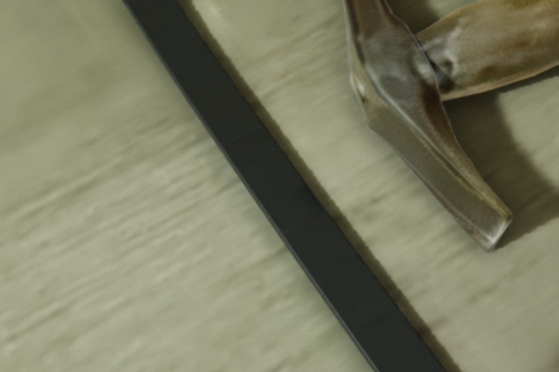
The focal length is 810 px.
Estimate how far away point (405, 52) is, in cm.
25.4
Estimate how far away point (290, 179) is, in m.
0.26
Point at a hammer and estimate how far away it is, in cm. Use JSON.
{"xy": [443, 59], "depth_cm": 25.4}
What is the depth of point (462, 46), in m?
0.25
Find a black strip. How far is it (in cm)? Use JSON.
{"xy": [391, 341], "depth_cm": 23.1}
